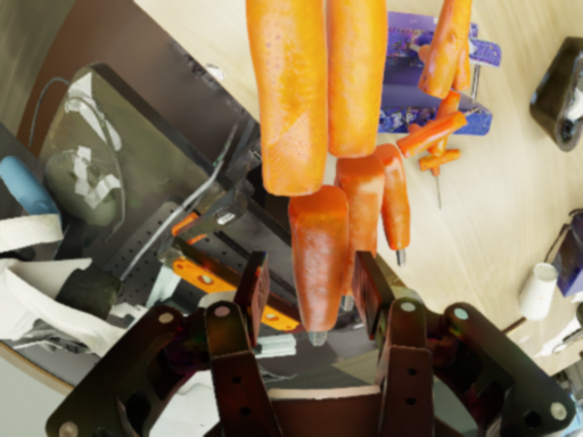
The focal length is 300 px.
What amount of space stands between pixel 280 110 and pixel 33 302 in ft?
0.83

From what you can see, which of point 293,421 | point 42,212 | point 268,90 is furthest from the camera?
point 42,212

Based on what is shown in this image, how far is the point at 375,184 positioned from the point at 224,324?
8.1 cm

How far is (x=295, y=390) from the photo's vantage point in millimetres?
65

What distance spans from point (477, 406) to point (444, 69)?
0.17 metres

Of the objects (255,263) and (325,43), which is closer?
(325,43)

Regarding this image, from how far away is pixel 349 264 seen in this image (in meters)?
0.15

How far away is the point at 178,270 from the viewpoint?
1.006 ft

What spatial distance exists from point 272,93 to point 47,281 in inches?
10.51

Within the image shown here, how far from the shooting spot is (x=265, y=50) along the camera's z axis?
67mm

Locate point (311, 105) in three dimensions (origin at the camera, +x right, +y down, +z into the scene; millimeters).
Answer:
(5, -31, 78)

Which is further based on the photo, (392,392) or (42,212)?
(42,212)

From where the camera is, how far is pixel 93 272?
0.24 meters

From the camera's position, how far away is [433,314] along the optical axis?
0.306ft

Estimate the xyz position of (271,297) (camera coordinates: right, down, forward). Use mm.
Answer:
(-25, 99, 362)

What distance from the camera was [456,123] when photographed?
0.18 meters

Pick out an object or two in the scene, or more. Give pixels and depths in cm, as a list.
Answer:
- white paper cup [543, 272]: 46.1 cm
- orange spirit level [190, 260]: 29.5 cm

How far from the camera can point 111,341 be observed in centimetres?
21.7
